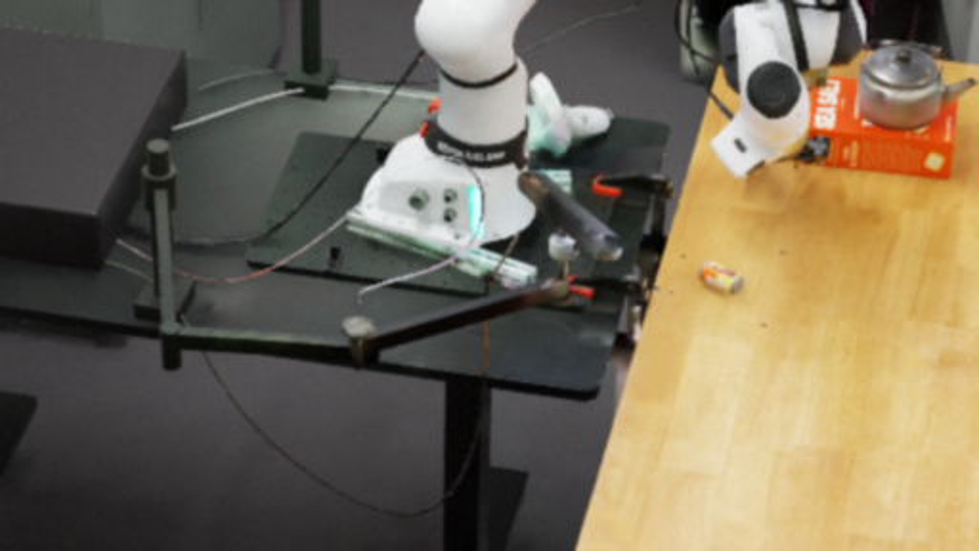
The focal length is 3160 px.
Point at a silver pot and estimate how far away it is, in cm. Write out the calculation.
Pixel: (901, 102)
Edge pixels: (858, 82), (965, 93)
Size in pixels = √((965 - 858)² + (93 - 82)²) = 108 px
Actual size ≈ 14.3 cm
Distance = focal length · actual size / size in pixels = 3160 · 14.3 / 108 = 418.4 cm
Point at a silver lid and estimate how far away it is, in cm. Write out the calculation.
Pixel: (905, 58)
Edge pixels: (866, 66), (936, 66)
Size in pixels = 936 - 866 = 70 px
Actual size ≈ 9.4 cm
Distance = focal length · actual size / size in pixels = 3160 · 9.4 / 70 = 424.3 cm
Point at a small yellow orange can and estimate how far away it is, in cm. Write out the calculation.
Pixel: (706, 270)
Edge pixels: (700, 268), (741, 287)
Size in pixels = √((741 - 700)² + (287 - 268)²) = 45 px
Actual size ≈ 5.9 cm
Distance = focal length · actual size / size in pixels = 3160 · 5.9 / 45 = 414.3 cm
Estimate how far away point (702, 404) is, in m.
3.87
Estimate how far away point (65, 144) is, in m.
4.13
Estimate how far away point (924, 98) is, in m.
4.21
